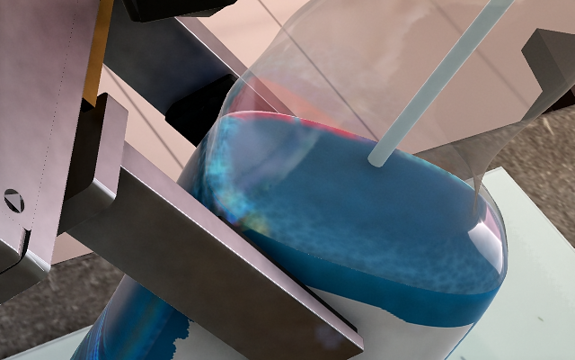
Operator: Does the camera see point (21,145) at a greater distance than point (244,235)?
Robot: no
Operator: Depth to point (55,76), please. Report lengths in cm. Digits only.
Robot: 26.4
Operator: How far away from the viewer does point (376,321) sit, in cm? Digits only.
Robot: 33.7
